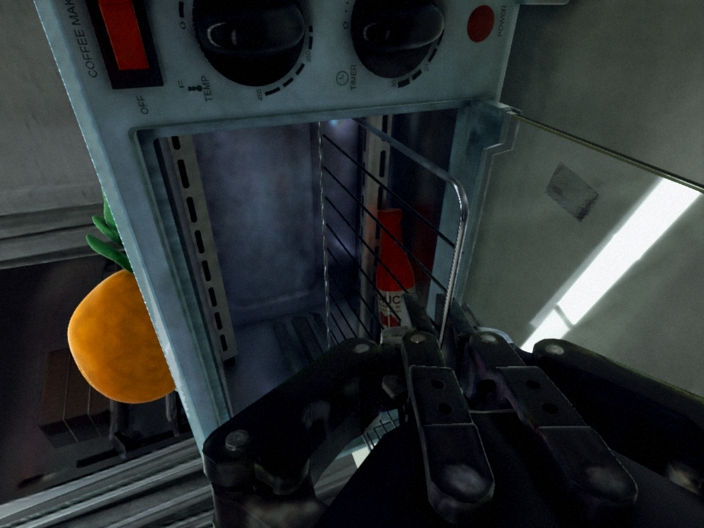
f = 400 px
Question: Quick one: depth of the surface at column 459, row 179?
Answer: 0.213m

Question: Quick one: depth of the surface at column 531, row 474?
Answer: 0.080m

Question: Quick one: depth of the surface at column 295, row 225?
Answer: 0.367m

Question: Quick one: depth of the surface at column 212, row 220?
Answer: 0.331m

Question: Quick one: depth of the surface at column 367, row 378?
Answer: 0.118m

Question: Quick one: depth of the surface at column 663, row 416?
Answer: 0.096m

